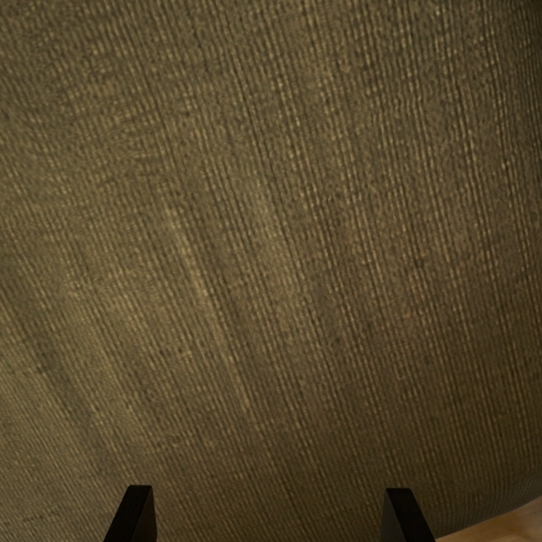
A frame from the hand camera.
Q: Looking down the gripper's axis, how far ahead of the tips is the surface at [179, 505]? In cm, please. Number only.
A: 10.5
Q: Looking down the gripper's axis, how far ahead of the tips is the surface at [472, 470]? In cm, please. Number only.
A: 10.7
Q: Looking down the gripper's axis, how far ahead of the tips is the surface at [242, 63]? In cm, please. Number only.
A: 10.7
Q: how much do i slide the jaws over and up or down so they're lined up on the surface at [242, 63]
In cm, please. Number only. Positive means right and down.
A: (-1.4, -15.6)
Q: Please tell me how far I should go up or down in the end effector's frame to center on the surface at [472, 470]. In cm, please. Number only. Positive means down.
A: 9.6
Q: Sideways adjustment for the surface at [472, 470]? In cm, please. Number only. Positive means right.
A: 14.0
